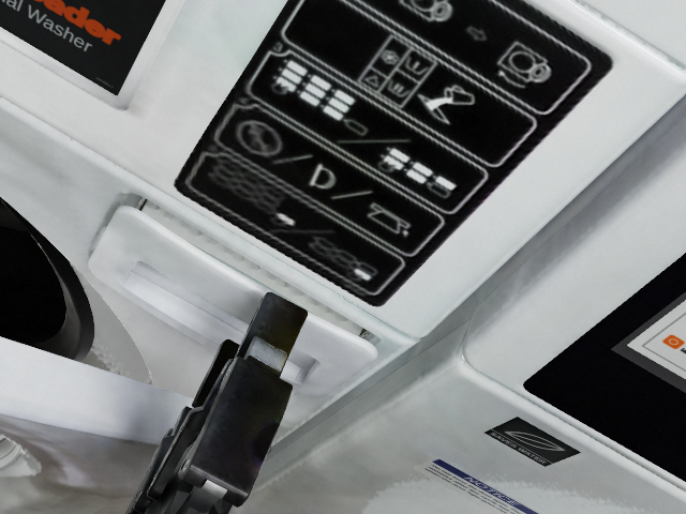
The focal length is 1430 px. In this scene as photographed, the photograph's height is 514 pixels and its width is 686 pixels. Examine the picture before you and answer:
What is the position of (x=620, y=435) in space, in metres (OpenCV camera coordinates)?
(0.128, 0.082, 0.660)

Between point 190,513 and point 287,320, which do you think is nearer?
point 190,513

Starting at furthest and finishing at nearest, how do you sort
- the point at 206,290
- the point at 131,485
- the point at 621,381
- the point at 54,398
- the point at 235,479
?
1. the point at 131,485
2. the point at 54,398
3. the point at 206,290
4. the point at 621,381
5. the point at 235,479

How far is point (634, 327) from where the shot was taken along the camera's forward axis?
0.598 metres

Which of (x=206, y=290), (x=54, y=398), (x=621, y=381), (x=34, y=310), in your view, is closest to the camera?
(x=621, y=381)

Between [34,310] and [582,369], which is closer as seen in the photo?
[582,369]

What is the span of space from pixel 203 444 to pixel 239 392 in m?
0.029

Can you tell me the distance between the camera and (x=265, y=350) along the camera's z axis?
24.16 inches

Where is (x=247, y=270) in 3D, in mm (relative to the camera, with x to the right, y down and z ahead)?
(-45, 6, 673)

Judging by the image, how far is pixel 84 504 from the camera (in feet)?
2.961

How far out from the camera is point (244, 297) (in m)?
0.667

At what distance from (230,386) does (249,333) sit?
0.047 metres

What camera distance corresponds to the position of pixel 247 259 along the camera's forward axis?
2.214ft

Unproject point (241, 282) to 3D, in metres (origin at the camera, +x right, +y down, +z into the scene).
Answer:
(-0.046, 0.012, 0.657)

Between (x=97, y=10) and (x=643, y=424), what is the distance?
11.88 inches

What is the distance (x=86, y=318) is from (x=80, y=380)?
5.04 inches

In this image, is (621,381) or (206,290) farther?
(206,290)

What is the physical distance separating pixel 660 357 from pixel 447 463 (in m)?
0.192

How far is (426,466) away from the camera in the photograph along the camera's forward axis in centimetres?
78.4

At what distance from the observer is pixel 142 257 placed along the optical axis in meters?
0.680

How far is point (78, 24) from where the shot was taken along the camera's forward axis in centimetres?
57.2

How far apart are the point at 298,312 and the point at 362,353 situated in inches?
1.96

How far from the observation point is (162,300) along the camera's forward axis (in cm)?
72.5
